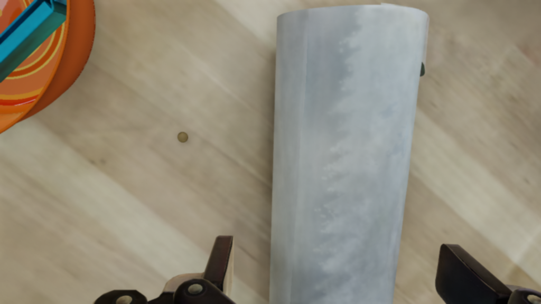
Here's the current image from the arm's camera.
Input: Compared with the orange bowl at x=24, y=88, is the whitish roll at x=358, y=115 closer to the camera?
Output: yes
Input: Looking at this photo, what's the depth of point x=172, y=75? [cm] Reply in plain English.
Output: The estimated depth of point x=172, y=75 from the camera is 18.2 centimetres.
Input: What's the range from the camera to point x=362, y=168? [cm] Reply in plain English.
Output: Point x=362, y=168 appears at a camera distance of 13.2 centimetres.
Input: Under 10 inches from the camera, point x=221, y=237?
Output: yes
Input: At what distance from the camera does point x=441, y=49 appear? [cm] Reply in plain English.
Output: Seen from the camera, point x=441, y=49 lies at a depth of 17.9 centimetres.
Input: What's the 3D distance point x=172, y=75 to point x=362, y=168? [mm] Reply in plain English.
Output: The distance separating point x=172, y=75 and point x=362, y=168 is roughly 106 millimetres.
